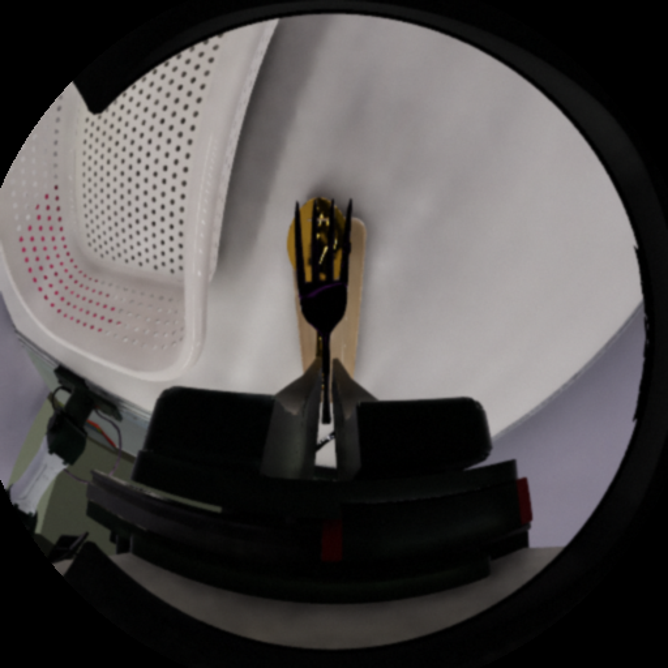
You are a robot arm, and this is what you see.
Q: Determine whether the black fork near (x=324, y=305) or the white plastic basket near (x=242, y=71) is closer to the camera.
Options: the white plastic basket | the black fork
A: the white plastic basket
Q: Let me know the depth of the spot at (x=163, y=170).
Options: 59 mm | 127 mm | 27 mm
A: 127 mm
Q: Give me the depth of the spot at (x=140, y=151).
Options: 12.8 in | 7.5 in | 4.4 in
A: 4.4 in
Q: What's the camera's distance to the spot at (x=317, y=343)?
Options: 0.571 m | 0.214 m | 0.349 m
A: 0.214 m
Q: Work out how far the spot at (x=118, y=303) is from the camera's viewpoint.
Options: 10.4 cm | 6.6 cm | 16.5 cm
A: 16.5 cm
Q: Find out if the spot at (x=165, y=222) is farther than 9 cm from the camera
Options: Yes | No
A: Yes
